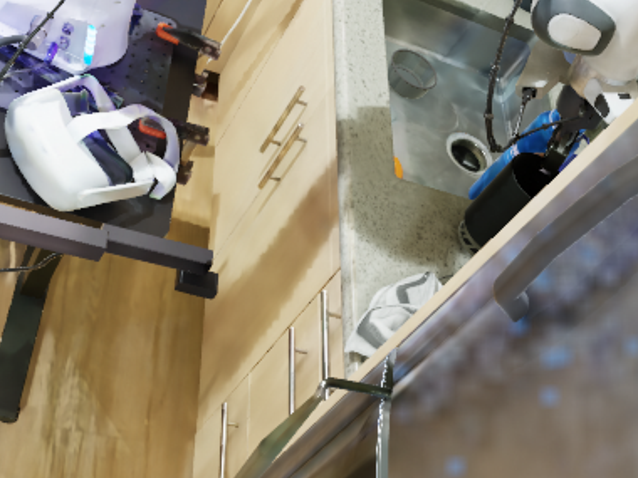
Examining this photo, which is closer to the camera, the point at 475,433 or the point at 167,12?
the point at 475,433

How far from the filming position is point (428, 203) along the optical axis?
1566 millimetres

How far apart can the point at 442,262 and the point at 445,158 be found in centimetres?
43.6

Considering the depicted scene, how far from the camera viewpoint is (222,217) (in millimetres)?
2240

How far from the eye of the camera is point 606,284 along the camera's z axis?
65.9 centimetres

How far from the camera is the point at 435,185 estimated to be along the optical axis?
183.5 cm

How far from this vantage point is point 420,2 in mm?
1945

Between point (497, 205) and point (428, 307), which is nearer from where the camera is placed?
point (428, 307)

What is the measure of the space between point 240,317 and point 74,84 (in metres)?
0.640

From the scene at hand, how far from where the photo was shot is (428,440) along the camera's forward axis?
0.831 m

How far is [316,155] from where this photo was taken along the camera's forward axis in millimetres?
1752

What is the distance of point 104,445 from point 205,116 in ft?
3.290

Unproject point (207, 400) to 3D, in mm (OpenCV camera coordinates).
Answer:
(-227, 329, 2000)

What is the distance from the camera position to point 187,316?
231.0 cm

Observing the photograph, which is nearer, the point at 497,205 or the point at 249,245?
the point at 497,205

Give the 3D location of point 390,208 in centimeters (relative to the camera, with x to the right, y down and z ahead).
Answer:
(11.3, -4.8, 152.0)

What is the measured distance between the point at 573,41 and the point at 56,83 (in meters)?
0.773
